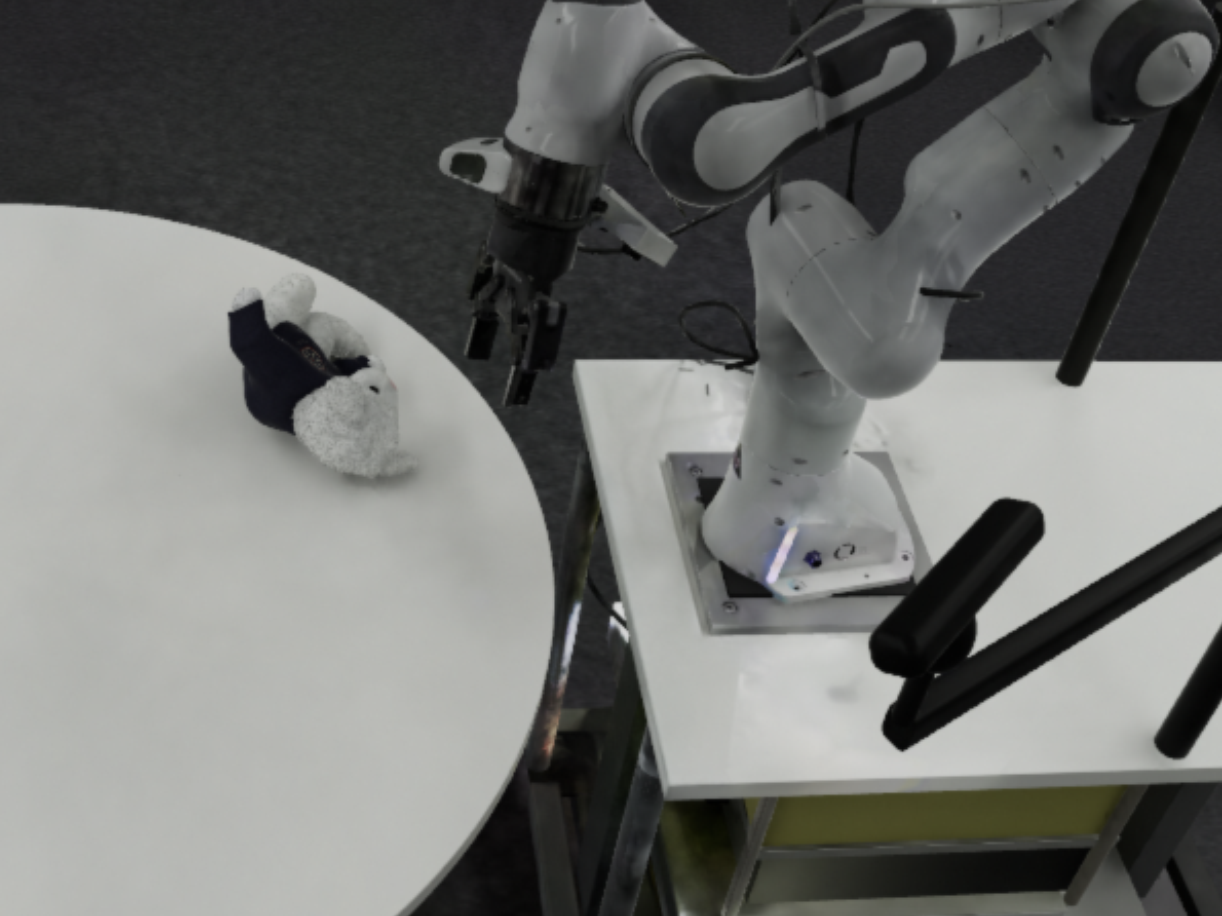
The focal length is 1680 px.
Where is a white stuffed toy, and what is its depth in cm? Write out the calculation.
Pixel: (317, 407)
Endpoints: (236, 293), (391, 474)
Span in the image = sqrt((391 - 236)**2 + (474 - 293)**2) = 238 px
True span ~ 25.6 cm
Distance from the camera = focal length * true span / span in the image = 1680 * 25.6 / 238 = 180.7 cm
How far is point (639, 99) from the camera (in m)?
1.308
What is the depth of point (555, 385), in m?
3.130
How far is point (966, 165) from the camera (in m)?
1.476
